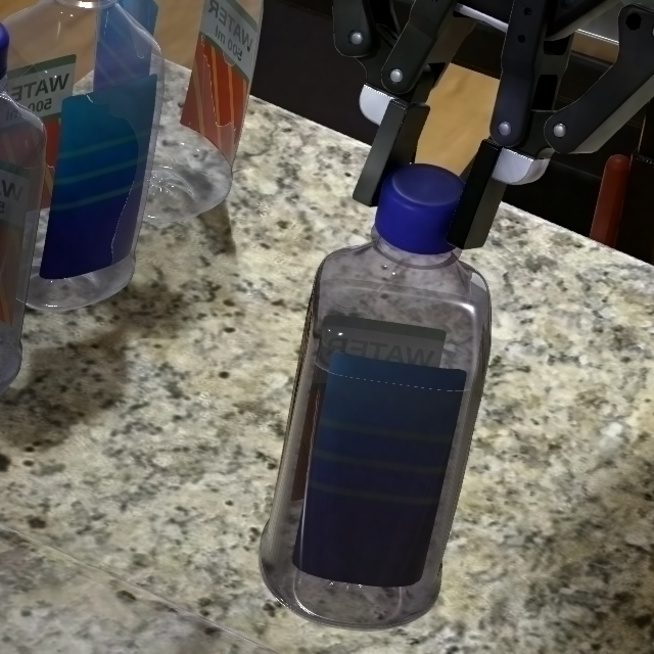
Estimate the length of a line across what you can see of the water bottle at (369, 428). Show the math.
Physical span ≈ 6.4 cm
Opposite edges: (289, 412), (469, 449)
Apparent span = √((469 - 289)² + (449 - 412)²) = 184 px
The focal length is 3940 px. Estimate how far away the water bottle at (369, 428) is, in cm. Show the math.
Distance = focal length · physical span / apparent span = 3940 · 6.4 / 184 = 137.0 cm
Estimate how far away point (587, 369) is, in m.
1.786
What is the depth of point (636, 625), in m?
1.648
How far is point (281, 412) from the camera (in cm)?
172.6
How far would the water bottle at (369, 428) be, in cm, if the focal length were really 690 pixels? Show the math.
Distance = focal length · physical span / apparent span = 690 · 6.4 / 184 = 24.0 cm
